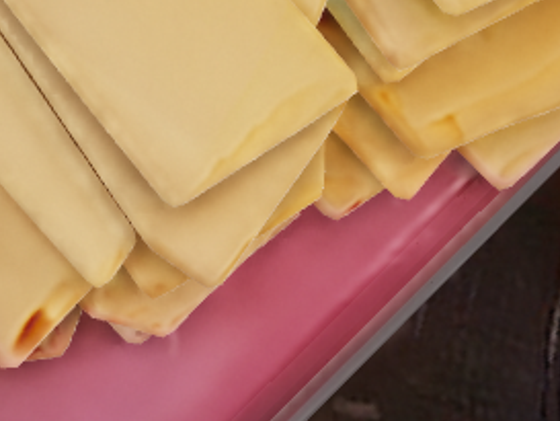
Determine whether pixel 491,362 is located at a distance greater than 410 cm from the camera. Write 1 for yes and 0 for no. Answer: 0
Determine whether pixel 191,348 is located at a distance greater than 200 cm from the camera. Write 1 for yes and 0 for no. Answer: 0
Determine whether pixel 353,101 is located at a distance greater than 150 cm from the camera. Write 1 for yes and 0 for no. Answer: 0
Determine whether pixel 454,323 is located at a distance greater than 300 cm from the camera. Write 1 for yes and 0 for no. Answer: 0
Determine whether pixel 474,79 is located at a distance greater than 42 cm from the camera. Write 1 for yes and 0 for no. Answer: 1
